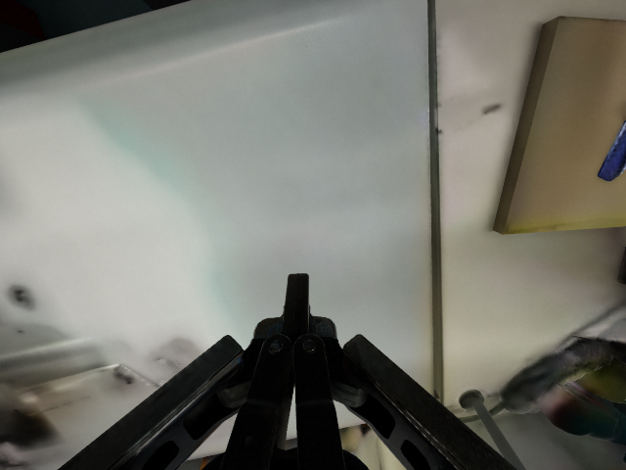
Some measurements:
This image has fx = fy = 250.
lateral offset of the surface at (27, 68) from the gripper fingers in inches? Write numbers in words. left: ten inches
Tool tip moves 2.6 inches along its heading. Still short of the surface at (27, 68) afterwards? yes
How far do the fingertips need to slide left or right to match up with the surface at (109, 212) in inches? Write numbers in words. left: eight inches
